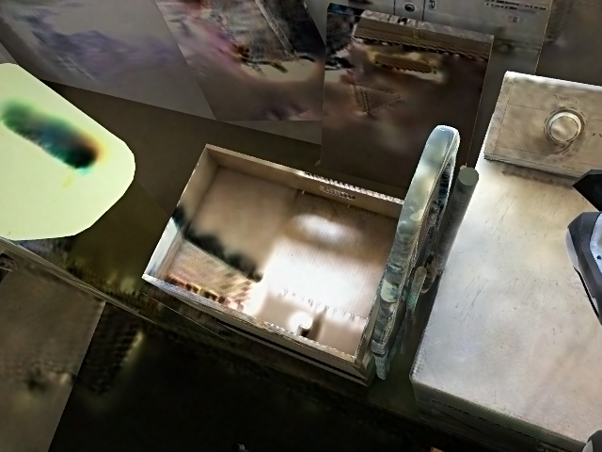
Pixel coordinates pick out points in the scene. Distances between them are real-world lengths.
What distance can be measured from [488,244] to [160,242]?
0.718 metres

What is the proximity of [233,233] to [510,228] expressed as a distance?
61.8 cm

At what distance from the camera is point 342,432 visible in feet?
6.618

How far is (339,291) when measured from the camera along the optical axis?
4.051ft

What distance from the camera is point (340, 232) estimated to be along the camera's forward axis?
1.282 metres

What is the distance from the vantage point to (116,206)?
1.865 metres

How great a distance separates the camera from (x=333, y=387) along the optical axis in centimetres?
209.0

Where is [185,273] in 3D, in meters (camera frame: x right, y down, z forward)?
(-0.271, 0.112, 1.329)

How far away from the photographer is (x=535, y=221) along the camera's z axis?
1.207m

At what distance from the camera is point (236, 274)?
1.300m

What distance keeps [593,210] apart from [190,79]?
5.625 feet

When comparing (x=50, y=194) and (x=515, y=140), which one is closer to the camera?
(x=515, y=140)

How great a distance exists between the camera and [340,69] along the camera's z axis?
5.612 feet

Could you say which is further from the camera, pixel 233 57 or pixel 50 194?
pixel 233 57

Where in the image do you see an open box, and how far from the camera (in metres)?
(334,258), 1.263 metres

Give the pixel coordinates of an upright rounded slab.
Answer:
(427,194)

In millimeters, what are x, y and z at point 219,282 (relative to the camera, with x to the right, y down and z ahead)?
(-188, 129, 1303)

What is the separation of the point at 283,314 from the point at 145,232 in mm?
984

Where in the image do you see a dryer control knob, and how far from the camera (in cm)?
(560, 131), 113.6 cm

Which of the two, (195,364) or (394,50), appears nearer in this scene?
(394,50)
